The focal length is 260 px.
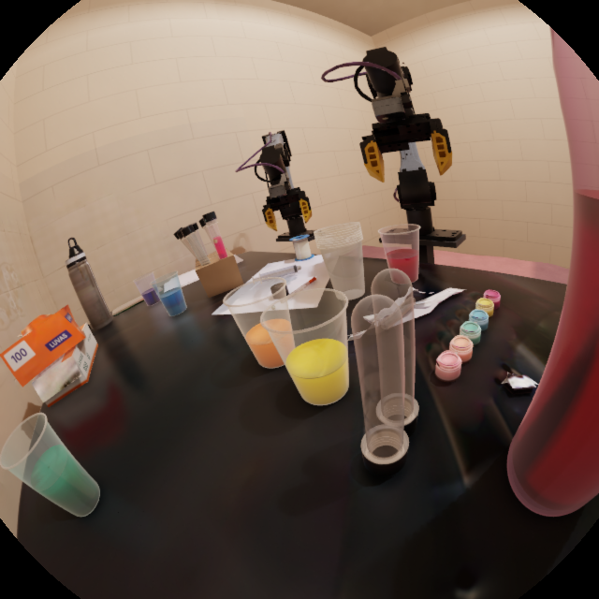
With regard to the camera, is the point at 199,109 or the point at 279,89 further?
the point at 279,89

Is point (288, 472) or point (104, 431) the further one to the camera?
point (104, 431)

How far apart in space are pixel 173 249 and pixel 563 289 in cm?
131.8

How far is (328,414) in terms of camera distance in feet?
0.655

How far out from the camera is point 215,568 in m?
0.088

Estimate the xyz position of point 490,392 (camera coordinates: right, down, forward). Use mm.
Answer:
(159, 77, 161)

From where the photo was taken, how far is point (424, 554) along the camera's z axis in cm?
7.6

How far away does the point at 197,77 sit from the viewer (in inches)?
35.98

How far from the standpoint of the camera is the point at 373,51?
0.846 feet

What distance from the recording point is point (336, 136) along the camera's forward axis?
1566 mm

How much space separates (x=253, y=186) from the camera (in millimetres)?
1276

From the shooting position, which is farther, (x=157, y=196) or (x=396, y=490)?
(x=157, y=196)

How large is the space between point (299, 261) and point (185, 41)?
1.481 m

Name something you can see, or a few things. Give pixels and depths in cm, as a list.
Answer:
- spool (300, 245): 64.3 cm
- orange carton (58, 329): 31.0 cm

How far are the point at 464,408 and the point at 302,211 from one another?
0.612 m

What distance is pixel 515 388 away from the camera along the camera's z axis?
145 millimetres

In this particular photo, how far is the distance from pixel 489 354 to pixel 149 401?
0.384 m

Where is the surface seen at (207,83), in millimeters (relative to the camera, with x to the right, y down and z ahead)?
(-494, -1156, 960)
